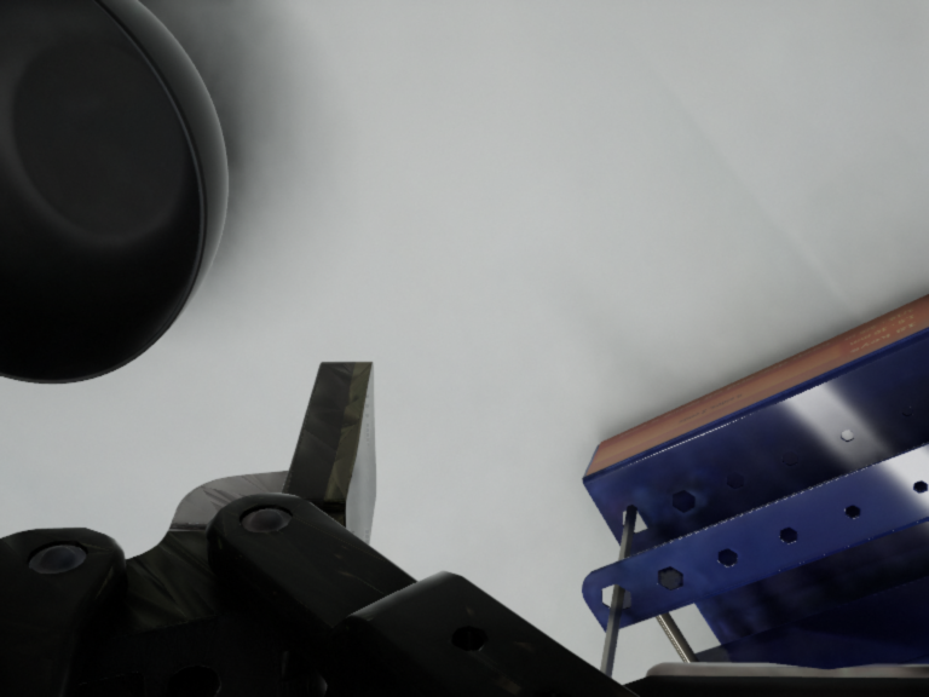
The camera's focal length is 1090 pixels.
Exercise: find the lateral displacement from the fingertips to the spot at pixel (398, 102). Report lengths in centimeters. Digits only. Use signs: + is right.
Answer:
-5.1
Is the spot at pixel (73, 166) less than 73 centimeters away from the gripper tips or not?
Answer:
Yes
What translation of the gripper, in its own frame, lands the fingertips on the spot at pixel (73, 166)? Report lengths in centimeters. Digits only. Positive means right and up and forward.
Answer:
(-19.4, -4.6, 31.4)
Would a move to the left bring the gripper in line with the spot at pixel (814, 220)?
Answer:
No
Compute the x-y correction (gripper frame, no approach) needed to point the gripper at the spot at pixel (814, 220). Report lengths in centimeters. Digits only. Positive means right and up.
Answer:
(9.7, -4.3)
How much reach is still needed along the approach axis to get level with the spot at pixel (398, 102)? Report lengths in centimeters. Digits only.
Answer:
27.2
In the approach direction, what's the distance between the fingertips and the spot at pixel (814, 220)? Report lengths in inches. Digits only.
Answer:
8.7
